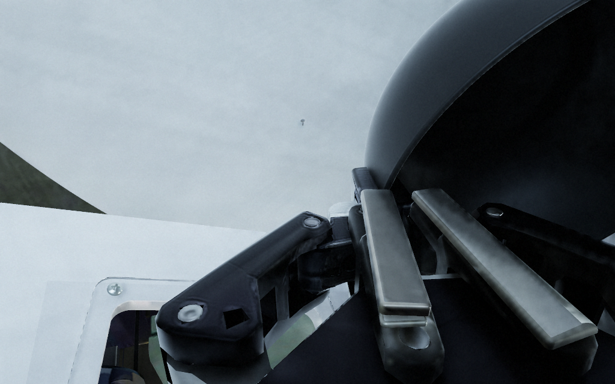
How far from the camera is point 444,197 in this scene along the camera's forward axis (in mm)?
111

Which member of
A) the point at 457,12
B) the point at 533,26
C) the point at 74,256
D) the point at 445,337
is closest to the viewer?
the point at 445,337

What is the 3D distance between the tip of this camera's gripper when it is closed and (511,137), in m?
0.119

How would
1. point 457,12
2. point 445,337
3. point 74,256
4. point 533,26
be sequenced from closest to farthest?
1. point 445,337
2. point 533,26
3. point 457,12
4. point 74,256

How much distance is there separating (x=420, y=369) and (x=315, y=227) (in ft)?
0.187

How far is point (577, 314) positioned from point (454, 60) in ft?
0.263

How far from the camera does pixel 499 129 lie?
0.756 ft

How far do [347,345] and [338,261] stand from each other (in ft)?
0.136

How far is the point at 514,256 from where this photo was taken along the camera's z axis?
0.282 ft

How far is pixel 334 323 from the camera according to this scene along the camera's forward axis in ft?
0.281

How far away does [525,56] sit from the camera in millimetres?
196

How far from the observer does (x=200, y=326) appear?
82mm

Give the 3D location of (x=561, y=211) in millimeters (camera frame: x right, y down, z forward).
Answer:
(147, 11, 233)

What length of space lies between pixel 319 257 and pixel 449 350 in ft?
0.156

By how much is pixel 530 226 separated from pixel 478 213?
1.4 cm

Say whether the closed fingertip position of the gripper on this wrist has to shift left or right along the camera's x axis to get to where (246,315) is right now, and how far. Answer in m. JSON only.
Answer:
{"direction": "left", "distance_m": 0.039}

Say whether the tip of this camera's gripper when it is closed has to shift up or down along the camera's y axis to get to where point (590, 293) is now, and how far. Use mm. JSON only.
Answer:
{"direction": "down", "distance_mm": 33}

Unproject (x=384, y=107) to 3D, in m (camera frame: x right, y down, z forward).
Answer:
(0.029, -0.032, 0.152)

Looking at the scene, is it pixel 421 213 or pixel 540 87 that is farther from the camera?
pixel 540 87

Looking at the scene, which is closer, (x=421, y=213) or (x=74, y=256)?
(x=421, y=213)

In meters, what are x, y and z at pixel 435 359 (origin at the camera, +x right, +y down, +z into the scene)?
(0.022, 0.029, 0.069)

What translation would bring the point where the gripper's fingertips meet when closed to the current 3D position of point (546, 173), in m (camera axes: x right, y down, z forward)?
(0.116, -0.006, 0.068)

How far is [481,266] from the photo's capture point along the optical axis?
8.3cm

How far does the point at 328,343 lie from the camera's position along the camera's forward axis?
0.081 meters

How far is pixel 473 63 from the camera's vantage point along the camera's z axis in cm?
11.5

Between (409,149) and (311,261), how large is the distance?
0.047m
